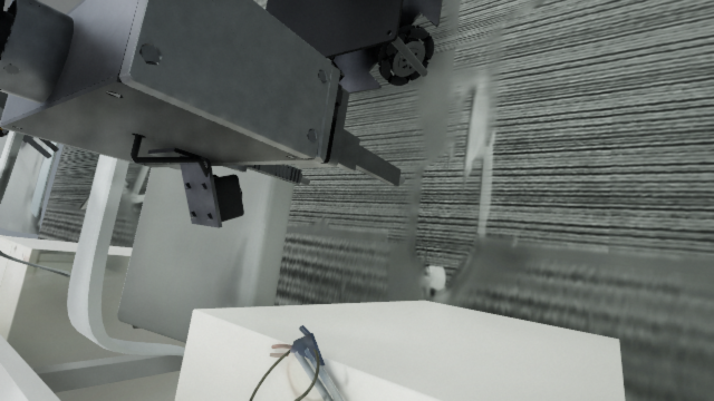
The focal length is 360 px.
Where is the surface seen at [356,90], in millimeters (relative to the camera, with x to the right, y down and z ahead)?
(-2, -327, 1063)

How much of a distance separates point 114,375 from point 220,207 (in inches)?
40.62

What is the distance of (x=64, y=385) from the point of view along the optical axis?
84.3 cm

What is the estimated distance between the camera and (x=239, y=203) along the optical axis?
197 mm

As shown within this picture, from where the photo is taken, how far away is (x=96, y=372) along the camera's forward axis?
0.90 meters

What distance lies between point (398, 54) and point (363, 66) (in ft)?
0.40

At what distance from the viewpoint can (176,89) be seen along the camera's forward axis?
0.327ft

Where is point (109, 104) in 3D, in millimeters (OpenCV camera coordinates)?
(-79, -31, 114)

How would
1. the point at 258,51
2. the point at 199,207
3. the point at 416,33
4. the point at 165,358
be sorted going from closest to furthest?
the point at 258,51 → the point at 199,207 → the point at 416,33 → the point at 165,358

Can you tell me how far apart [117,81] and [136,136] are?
2.56 inches

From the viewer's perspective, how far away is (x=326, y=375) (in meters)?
0.28

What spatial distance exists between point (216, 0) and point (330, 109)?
5.8 cm

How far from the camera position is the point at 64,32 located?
0.423 ft

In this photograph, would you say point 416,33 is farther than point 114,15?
Yes

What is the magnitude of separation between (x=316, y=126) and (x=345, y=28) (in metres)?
0.83

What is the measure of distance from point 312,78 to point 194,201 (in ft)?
0.33

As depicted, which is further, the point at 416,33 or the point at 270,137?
the point at 416,33

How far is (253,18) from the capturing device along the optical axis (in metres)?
0.12

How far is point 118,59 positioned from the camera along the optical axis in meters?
0.10

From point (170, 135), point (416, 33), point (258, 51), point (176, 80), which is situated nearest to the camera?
point (176, 80)

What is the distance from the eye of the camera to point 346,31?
2.858 ft

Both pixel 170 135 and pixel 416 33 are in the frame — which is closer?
pixel 170 135

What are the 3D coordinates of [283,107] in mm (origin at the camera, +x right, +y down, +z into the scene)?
(-27, -34, 131)
